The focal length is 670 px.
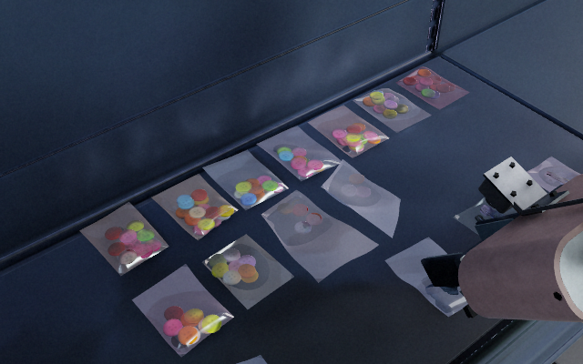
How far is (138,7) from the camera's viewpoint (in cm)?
51.9

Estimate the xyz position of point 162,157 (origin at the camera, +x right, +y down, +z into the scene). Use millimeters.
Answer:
(-120, -23, 623)

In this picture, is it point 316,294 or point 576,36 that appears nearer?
point 316,294

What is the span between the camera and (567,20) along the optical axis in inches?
33.75

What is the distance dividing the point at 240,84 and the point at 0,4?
0.237 m

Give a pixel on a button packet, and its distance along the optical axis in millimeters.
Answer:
(285,144), 670 millimeters

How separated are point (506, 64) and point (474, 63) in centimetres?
3.7

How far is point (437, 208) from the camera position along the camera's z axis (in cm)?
61.1

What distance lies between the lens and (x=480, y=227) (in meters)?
0.522

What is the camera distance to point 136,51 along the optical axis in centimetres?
54.0

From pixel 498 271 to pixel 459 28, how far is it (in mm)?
517

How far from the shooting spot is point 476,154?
2.187 feet

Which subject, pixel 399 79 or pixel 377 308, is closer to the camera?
pixel 377 308

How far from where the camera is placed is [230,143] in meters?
0.671

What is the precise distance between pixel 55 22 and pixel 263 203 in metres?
0.239

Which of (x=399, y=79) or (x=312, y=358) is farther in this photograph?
(x=399, y=79)

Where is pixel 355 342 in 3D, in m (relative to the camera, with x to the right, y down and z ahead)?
(0.049, 0.122, 0.507)

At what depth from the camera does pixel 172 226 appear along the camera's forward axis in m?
0.595
